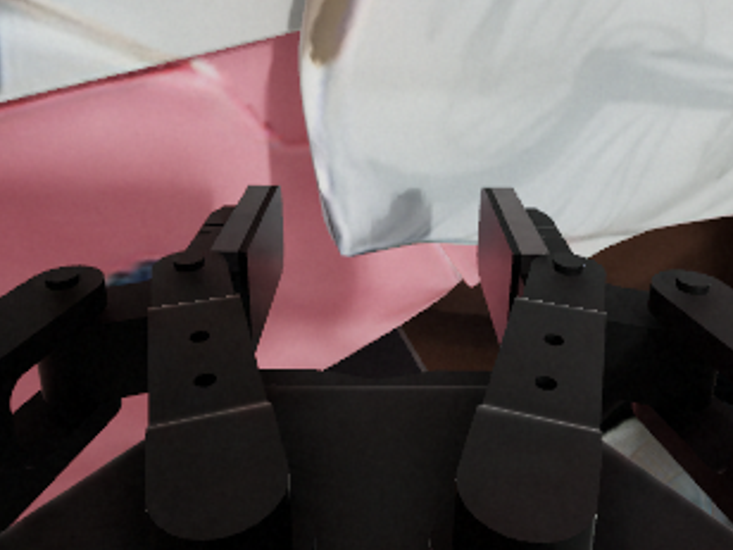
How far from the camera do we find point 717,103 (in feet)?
0.704

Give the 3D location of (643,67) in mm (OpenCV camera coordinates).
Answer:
(86, -65, 200)

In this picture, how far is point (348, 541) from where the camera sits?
6.7 cm

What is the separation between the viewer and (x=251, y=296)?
0.414 feet

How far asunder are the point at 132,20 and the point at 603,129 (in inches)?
5.81

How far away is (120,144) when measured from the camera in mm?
215

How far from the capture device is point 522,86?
0.192 meters

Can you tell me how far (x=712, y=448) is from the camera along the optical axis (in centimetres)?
10.4

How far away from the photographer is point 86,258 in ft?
0.753

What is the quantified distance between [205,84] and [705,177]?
17.9 centimetres

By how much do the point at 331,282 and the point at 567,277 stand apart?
0.160 metres

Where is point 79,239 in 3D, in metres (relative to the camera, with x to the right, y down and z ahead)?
(-0.093, -0.014, 0.225)

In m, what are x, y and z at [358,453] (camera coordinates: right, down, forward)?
(-0.001, 0.018, 0.077)

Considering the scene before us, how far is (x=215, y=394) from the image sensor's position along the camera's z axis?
77 millimetres

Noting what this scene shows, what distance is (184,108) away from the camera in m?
0.216
